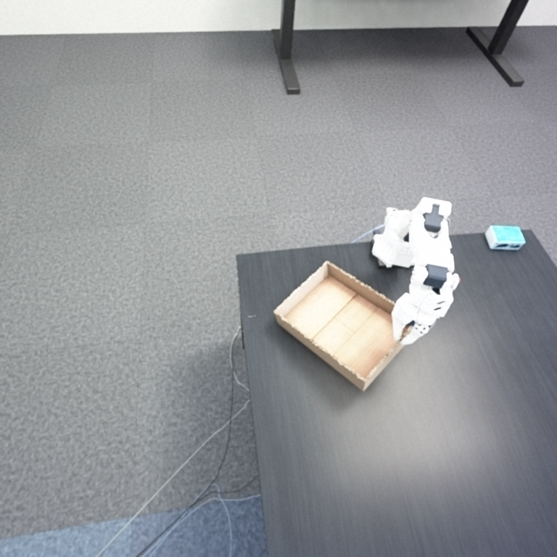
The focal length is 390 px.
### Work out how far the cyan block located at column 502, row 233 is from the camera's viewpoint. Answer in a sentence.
It's 956 mm away.

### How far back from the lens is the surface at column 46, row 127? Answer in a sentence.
Its depth is about 1822 mm.

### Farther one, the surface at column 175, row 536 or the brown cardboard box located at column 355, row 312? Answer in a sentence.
It's the surface at column 175, row 536.

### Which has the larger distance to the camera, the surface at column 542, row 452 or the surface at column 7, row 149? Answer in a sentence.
The more distant is the surface at column 7, row 149.

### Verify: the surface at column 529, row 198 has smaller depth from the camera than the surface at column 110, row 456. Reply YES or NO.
NO.

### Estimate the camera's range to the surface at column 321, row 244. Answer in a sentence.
The surface at column 321, row 244 sits about 1522 mm away.

